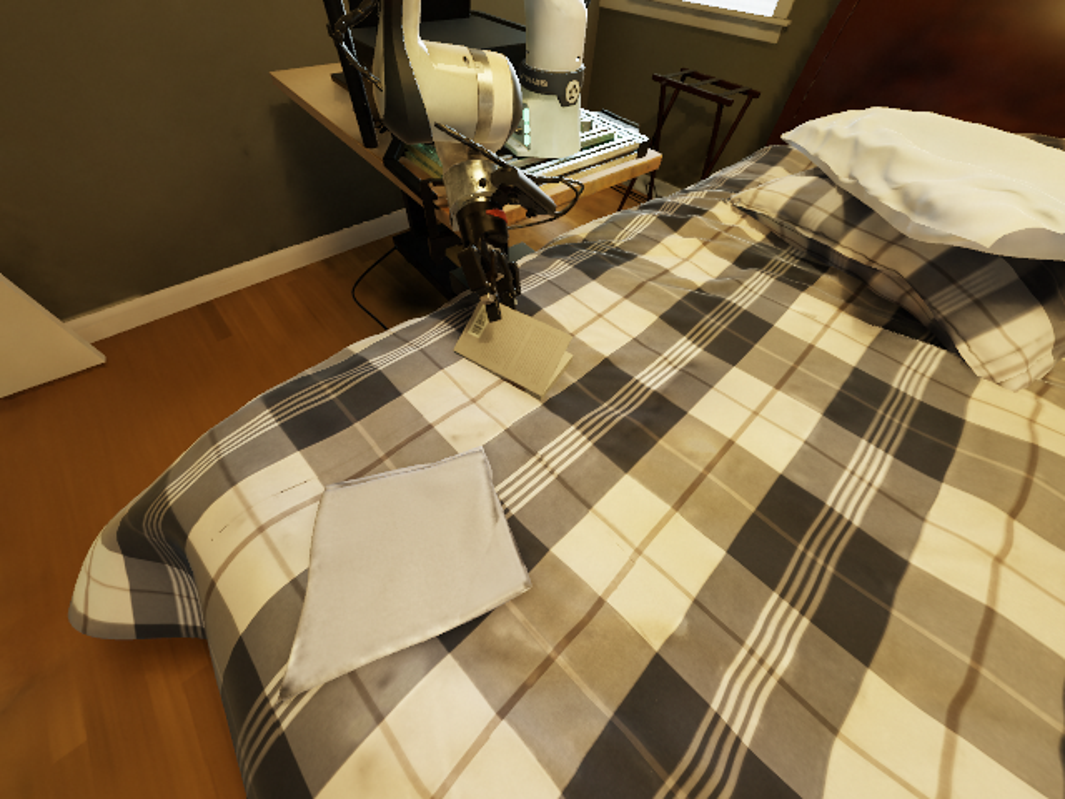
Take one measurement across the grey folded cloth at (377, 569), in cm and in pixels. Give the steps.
Actual span ≈ 20.2 cm
Opposite edges: (340, 482), (409, 645)
Span in pixels = √((409 − 340)² + (645 − 482)²) = 177 px
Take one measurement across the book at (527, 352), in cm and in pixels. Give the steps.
Actual span ≈ 17.9 cm
Opposite edges: (469, 321), (563, 372)
Span in pixels = √((563 − 469)² + (372 − 321)²) = 107 px
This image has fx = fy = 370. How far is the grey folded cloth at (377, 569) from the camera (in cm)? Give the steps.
Depth = focal length × actual span ÷ span in pixels = 370 × 20.2 ÷ 177 = 42.2 cm
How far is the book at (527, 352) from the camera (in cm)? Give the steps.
Depth = focal length × actual span ÷ span in pixels = 370 × 17.9 ÷ 107 = 61.9 cm
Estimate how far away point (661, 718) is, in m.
0.354
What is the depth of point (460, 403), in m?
0.566
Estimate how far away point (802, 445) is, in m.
0.553
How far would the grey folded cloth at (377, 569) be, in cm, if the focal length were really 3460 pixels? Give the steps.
Depth = focal length × actual span ÷ span in pixels = 3460 × 20.2 ÷ 177 = 394.9 cm
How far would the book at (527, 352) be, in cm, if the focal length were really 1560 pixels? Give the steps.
Depth = focal length × actual span ÷ span in pixels = 1560 × 17.9 ÷ 107 = 261.0 cm
